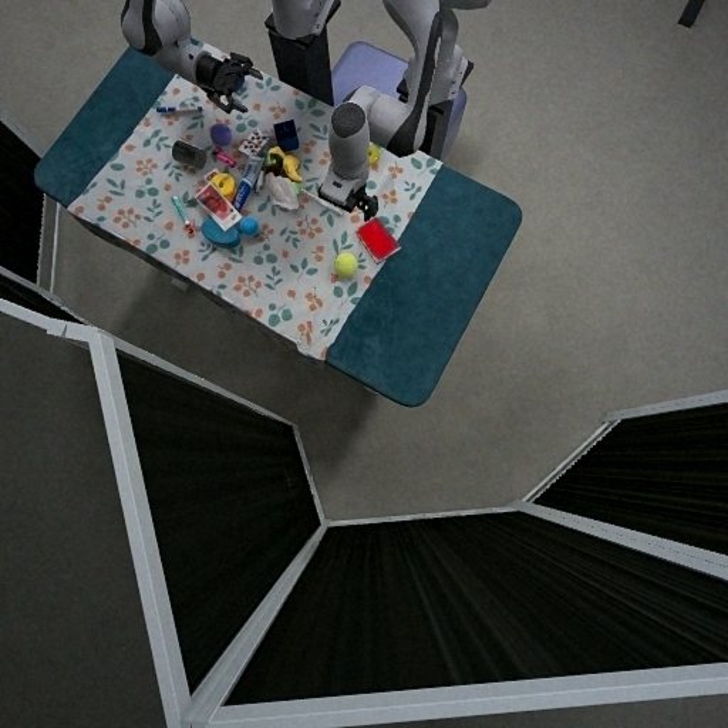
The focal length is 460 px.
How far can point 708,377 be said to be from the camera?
200.8 centimetres

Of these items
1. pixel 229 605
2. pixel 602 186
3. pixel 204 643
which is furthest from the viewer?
pixel 602 186

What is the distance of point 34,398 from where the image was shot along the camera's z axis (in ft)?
6.625

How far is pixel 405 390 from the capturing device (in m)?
1.275

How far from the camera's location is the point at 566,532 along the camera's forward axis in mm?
1247

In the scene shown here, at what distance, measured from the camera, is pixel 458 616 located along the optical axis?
0.678 m

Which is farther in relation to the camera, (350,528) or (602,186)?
(602,186)

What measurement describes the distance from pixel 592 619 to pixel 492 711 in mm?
270

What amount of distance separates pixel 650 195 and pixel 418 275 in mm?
1567

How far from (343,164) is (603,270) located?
1.608 m

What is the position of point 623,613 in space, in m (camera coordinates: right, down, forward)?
(0.359, 0.345, 0.636)

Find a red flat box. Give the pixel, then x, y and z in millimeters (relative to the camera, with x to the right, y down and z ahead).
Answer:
(376,241), at (36, -361, 1352)

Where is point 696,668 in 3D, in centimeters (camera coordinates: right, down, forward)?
(33.0, 30.3, 45.8)

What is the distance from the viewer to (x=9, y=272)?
70.96 inches

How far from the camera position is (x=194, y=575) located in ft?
1.884

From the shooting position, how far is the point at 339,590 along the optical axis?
868 mm

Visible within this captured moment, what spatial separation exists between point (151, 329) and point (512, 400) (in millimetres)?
1638

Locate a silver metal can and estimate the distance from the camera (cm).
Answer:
(185, 151), 136.3 cm

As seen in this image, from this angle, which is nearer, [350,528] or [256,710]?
[256,710]

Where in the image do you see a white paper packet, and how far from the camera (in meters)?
(285,186), 1.378 meters
